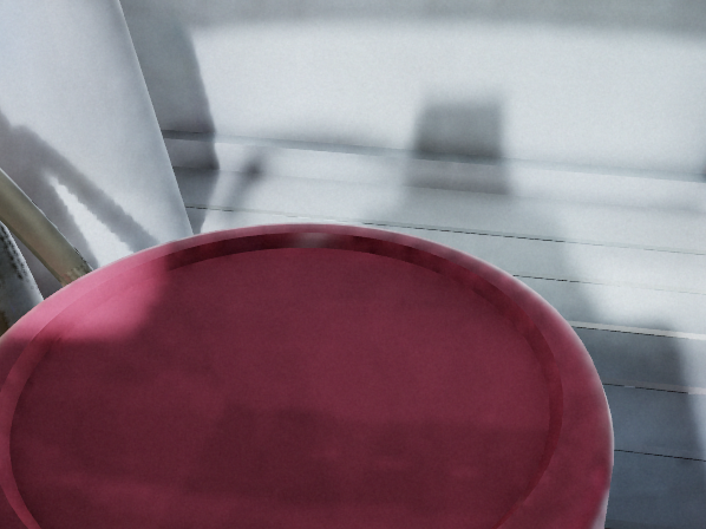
Given pixel (694, 193) and pixel (625, 299), the closer one to the gripper is pixel (625, 299).
